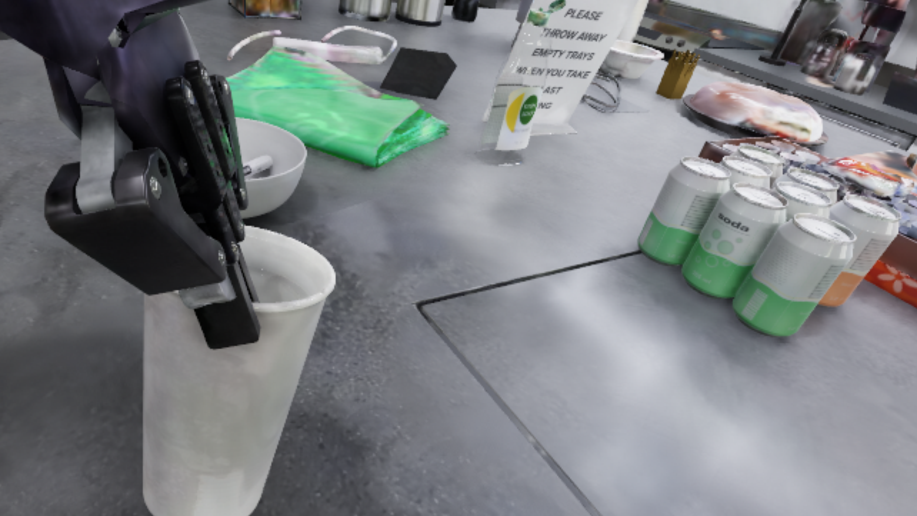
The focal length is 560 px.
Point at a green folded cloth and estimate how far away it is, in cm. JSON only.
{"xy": [290, 75], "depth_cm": 95.7}
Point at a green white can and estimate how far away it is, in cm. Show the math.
Location: (787, 283)
Edges: (756, 331), (830, 220)
Size in pixels = √((830 - 756)² + (331 - 220)²) = 133 px
Real size ≈ 13.1 cm
Distance = focal length × real size / size in pixels = 560 × 13.1 / 133 = 55.2 cm
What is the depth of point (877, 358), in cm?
59.7
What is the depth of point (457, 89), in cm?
118.5
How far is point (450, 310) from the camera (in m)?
0.557
